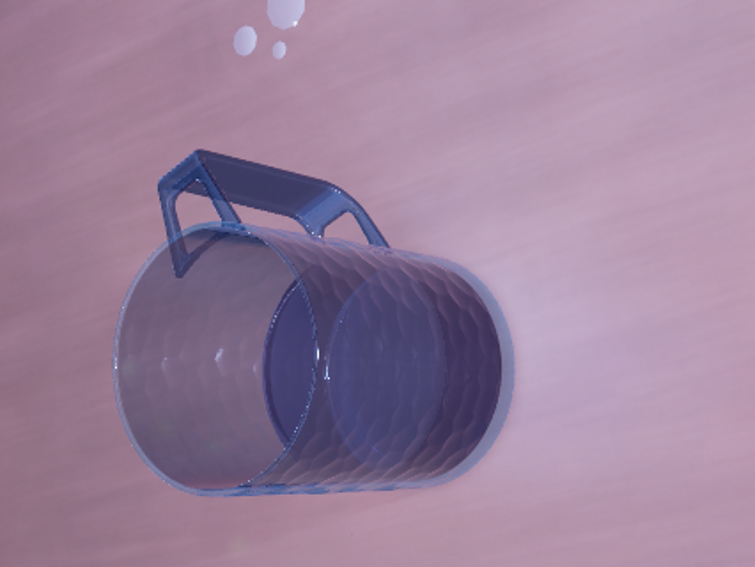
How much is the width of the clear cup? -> 119 mm.
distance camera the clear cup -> 672 mm.
